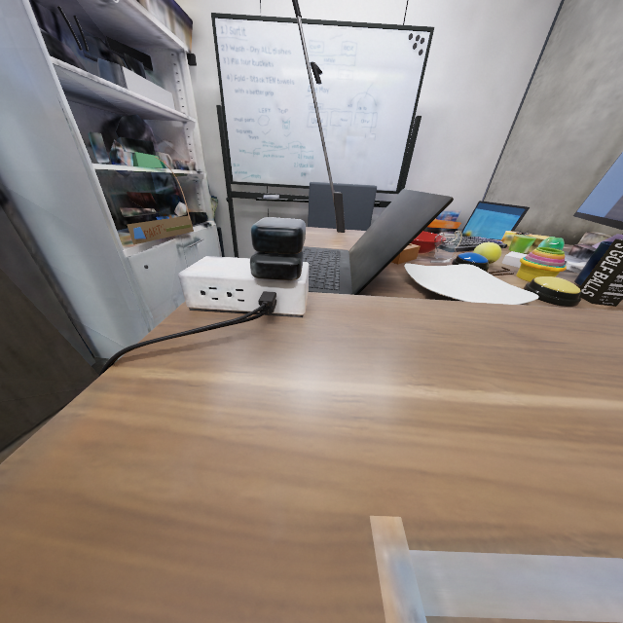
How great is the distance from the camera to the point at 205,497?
116 millimetres

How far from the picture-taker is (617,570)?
100mm

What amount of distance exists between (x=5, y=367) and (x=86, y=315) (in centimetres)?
43.5

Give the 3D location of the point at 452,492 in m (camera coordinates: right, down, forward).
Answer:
(0.078, 0.100, 0.123)

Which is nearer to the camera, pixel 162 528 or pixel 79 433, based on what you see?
pixel 162 528

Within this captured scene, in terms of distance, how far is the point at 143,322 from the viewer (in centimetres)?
123.4

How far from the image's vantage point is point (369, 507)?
116mm

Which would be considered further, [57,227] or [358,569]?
[57,227]

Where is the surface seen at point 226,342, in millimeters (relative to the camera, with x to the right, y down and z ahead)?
(-85, 31, 222)

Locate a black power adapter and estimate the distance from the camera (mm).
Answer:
(287, 240), 218 mm

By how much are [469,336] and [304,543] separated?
248 millimetres

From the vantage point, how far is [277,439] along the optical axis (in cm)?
14.3

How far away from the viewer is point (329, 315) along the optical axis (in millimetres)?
274

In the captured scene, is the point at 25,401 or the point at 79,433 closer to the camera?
the point at 79,433

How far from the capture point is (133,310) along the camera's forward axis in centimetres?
119.7

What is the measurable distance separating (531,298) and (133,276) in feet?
4.829

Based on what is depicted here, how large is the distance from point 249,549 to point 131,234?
131.7cm

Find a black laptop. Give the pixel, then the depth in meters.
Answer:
(372,254), 0.473 meters

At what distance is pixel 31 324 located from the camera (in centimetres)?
89.4

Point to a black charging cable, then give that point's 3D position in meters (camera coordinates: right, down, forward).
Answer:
(205, 328), at (-0.092, 0.015, 0.195)
